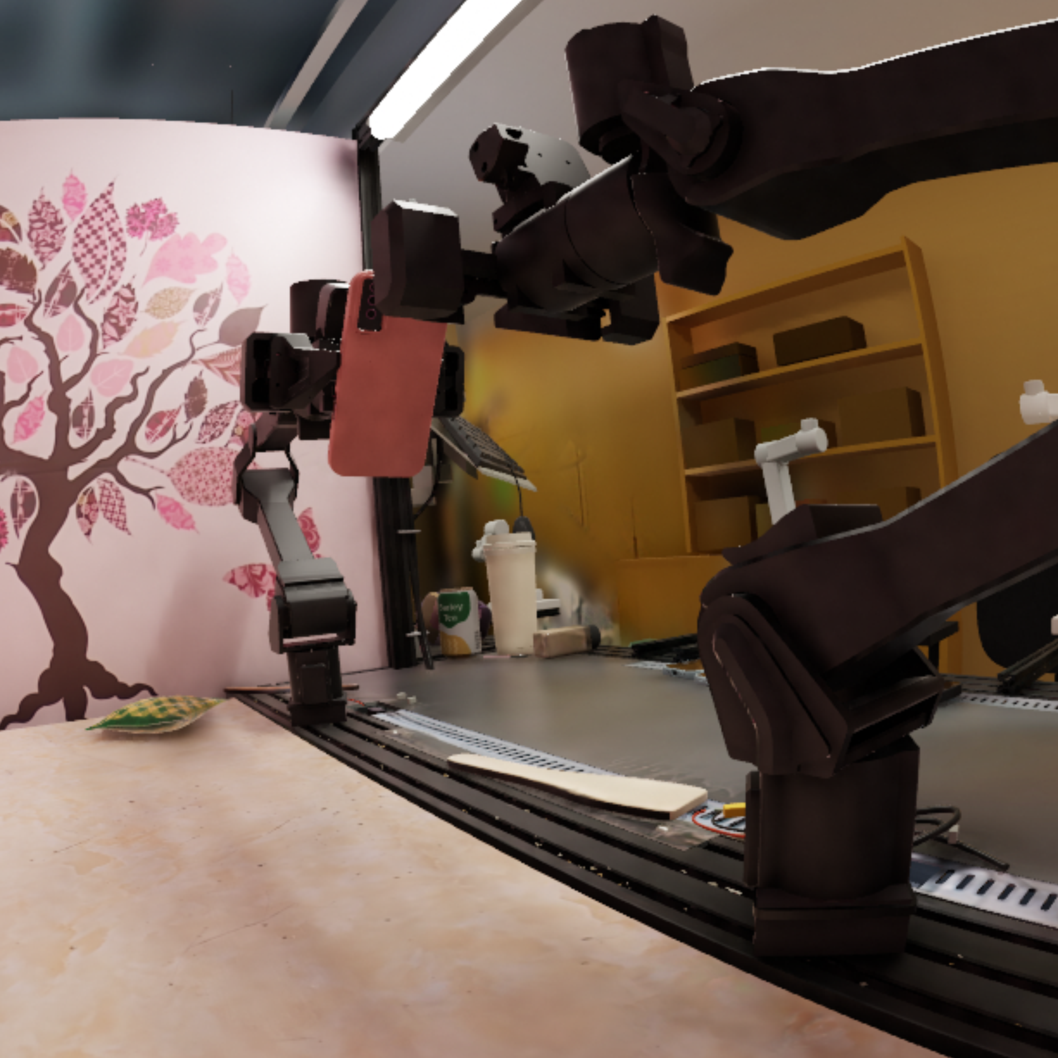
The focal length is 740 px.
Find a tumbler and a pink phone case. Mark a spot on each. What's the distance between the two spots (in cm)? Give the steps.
Tumbler: at (513, 575), depth ≈ 116.2 cm
Pink phone case: at (373, 387), depth ≈ 50.0 cm
Offset in the image plane ≈ 17.9 cm
Depth offset = 116.2 - 50.0 = 66.2 cm
Straight-line distance = sqrt(offset in the image plane^2 + depth offset^2) = sqrt(17.9^2 + 66.2^2) = 68.6 cm
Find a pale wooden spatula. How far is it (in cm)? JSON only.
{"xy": [606, 793], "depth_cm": 45.1}
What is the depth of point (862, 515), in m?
0.249
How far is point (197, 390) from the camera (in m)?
1.013
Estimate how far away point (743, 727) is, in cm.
24.8
